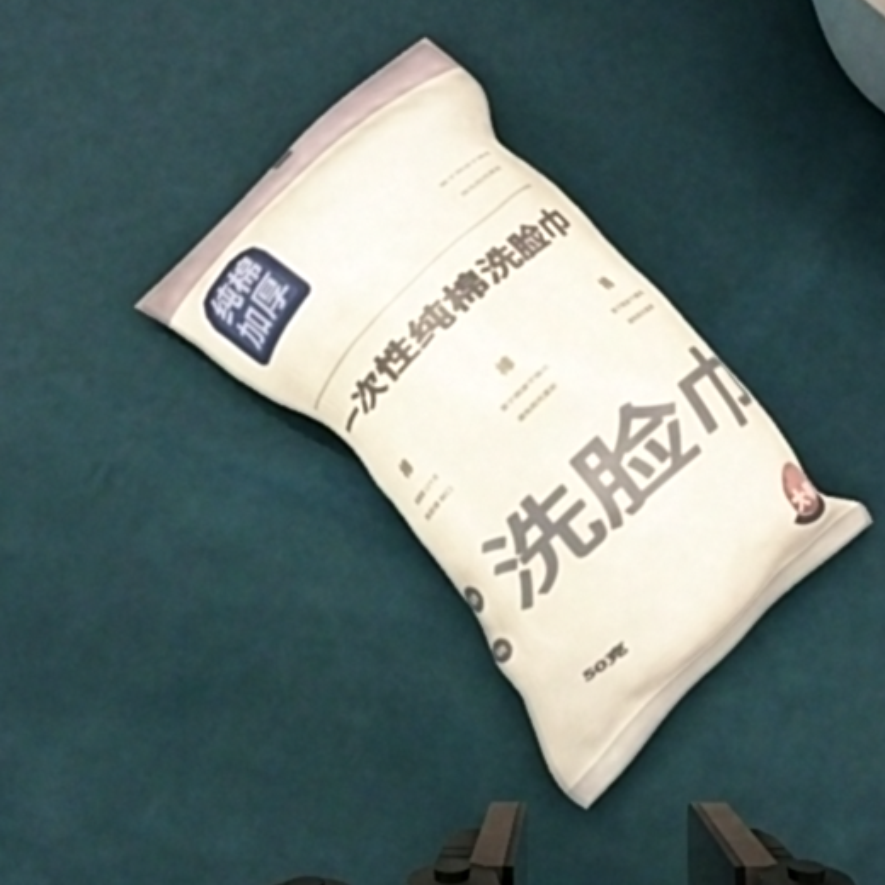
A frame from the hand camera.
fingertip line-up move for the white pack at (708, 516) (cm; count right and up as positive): 2.8, 6.8
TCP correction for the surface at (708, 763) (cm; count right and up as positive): 3.2, 0.2
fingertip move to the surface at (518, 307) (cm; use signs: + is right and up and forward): -1.9, 12.0, 4.1
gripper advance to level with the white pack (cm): 4.5
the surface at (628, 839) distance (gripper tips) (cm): 7.8
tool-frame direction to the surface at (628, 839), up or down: down
